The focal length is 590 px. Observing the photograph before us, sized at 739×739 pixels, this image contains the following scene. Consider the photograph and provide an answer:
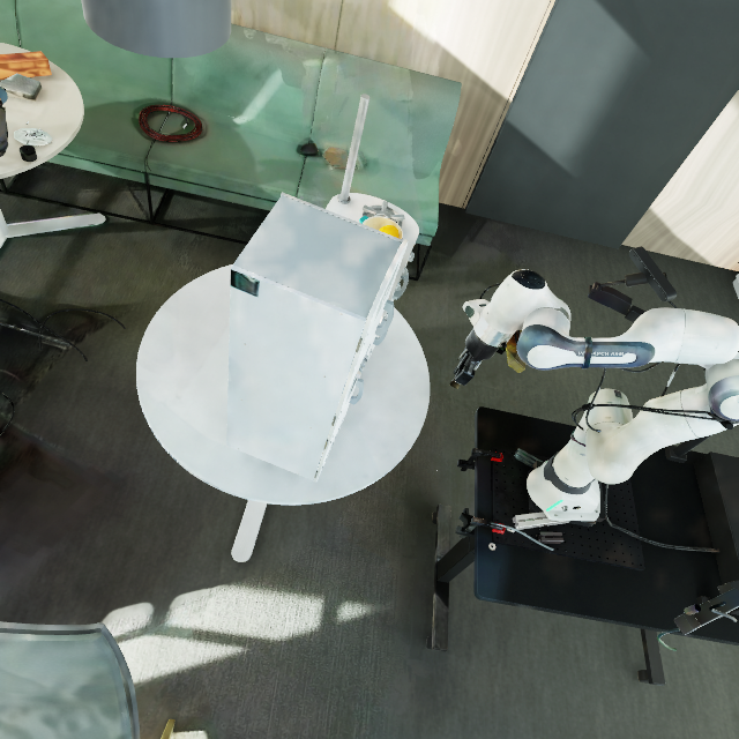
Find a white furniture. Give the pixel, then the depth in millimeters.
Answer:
(285,402), 1445 millimeters

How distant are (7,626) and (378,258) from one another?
3.627 feet

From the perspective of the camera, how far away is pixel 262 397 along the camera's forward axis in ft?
4.803

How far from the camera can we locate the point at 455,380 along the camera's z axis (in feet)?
4.593

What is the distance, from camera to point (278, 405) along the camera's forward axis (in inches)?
57.82

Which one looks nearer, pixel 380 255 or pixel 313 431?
pixel 380 255

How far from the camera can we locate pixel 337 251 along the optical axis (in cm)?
121.5

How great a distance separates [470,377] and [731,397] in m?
0.520

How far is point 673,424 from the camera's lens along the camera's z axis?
130.2cm

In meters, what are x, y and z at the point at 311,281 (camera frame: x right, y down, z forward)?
(-0.115, -0.174, 1.153)

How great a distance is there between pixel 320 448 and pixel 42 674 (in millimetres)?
802

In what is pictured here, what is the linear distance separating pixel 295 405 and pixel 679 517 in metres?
1.261

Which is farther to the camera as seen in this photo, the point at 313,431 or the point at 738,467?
the point at 738,467

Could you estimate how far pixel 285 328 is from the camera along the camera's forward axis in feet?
3.999

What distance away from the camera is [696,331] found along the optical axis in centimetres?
114.0

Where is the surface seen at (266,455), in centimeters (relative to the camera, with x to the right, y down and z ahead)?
(-30.1, 25.1, 170.9)

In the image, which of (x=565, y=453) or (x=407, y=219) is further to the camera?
(x=407, y=219)

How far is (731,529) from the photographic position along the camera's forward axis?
67.89 inches
